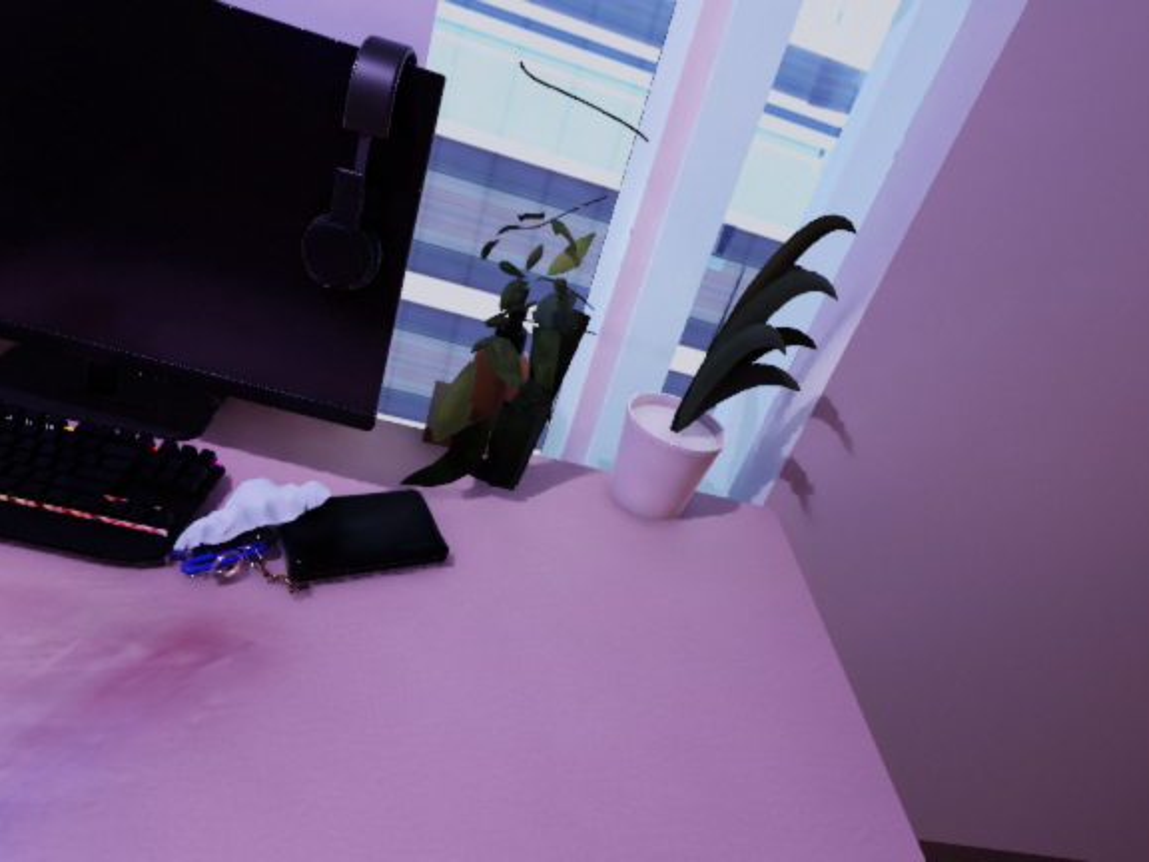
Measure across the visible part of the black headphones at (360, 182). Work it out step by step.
Real span: about 22.2 cm
Opposite edges: (331, 286), (401, 44)
Apparent span = sqrt((401 - 331)^2 + (286 - 44)^2) = 252 px
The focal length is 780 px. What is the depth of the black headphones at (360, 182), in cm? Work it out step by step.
Depth = focal length * real span / apparent span = 780 * 22.2 / 252 = 68.7 cm
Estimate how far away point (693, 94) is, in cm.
97.5
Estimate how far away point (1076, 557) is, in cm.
127.9
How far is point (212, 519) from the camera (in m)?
0.741
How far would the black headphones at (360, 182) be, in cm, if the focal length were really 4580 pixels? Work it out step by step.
Depth = focal length * real span / apparent span = 4580 * 22.2 / 252 = 403.5 cm
